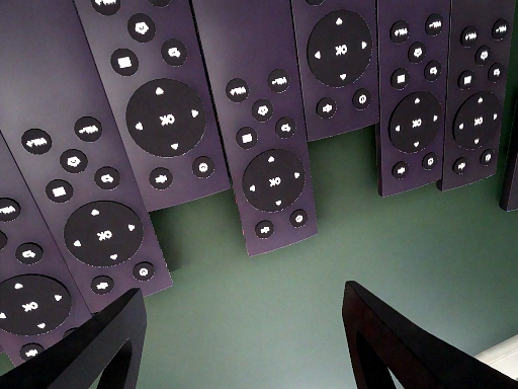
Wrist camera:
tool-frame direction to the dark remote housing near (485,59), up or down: Up.
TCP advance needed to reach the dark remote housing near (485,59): 12.0 cm.
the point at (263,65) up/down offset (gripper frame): 5.9 cm up.
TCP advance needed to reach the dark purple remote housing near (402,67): 10.6 cm.
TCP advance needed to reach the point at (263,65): 8.6 cm.
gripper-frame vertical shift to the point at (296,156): 1.5 cm up.
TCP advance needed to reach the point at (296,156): 8.6 cm.
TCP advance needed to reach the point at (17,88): 5.9 cm.
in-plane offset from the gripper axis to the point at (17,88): 8.6 cm left / 5.4 cm up.
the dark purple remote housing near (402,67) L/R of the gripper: Right.
